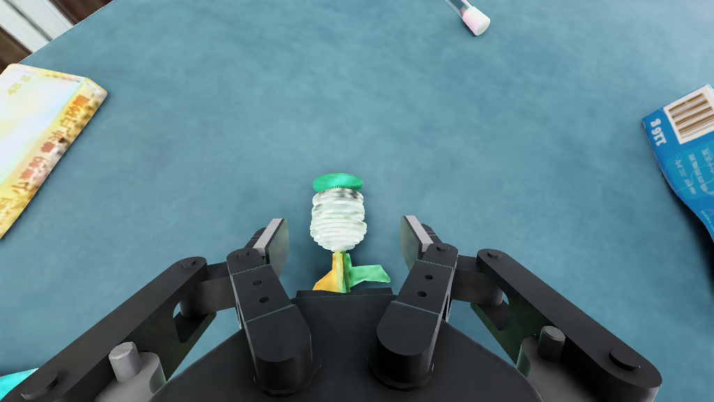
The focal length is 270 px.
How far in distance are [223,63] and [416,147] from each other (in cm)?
20.7

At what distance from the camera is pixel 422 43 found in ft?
0.950

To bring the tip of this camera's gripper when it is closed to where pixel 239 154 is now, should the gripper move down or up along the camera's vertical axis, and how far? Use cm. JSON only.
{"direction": "up", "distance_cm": 5.8}

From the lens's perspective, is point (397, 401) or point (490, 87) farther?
point (490, 87)

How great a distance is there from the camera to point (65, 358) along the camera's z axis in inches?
2.46

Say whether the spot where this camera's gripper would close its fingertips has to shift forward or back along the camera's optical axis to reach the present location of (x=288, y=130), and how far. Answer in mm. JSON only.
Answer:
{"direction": "forward", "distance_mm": 86}

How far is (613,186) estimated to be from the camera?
0.231 m

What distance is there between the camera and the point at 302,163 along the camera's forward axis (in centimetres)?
22.8

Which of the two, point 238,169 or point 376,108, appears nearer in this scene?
point 238,169

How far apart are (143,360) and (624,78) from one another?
0.429 m

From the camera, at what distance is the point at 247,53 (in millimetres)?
275

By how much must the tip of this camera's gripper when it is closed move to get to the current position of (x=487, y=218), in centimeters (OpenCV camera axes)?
(11.1, -0.5, 6.2)

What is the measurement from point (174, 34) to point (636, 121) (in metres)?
0.468

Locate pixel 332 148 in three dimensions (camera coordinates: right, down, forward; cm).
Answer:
(-2.1, -4.6, 23.5)

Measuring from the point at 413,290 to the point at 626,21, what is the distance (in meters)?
0.449

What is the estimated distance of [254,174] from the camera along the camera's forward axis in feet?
0.731

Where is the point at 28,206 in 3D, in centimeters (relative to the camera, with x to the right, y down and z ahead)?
(-24.9, 0.4, 20.5)

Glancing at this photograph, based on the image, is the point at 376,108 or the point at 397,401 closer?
the point at 397,401

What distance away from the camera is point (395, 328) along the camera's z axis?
0.061 metres

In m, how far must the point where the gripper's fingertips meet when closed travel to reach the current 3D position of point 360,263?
0.053

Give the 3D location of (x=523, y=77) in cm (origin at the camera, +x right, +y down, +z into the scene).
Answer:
(17.0, -12.6, 27.6)

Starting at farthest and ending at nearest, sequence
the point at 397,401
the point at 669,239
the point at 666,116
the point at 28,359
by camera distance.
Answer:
the point at 666,116 > the point at 669,239 > the point at 28,359 > the point at 397,401

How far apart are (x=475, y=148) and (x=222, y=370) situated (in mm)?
241

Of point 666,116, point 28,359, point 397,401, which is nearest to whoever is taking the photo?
point 397,401

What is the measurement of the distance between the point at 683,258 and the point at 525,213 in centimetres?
12.2

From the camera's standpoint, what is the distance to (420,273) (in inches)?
3.36

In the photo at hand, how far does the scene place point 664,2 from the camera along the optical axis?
33.4 cm
